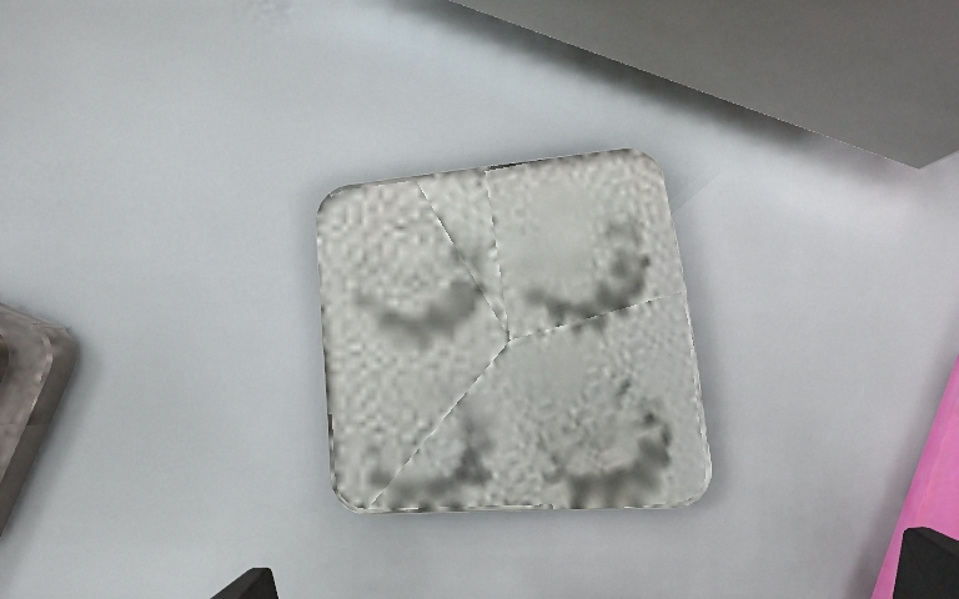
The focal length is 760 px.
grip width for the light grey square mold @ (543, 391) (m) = 0.078
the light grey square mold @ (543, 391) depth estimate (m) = 0.159
